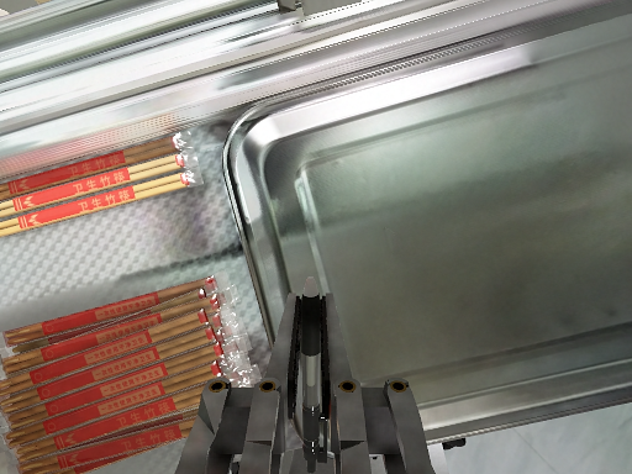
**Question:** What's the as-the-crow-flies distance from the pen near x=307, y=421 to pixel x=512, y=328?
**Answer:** about 18.2cm

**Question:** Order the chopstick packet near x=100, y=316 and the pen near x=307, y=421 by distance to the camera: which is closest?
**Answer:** the pen

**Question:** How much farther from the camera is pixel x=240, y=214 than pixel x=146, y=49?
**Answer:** about 5.0cm

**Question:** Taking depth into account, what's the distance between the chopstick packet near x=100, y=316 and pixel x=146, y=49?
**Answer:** about 21.5cm

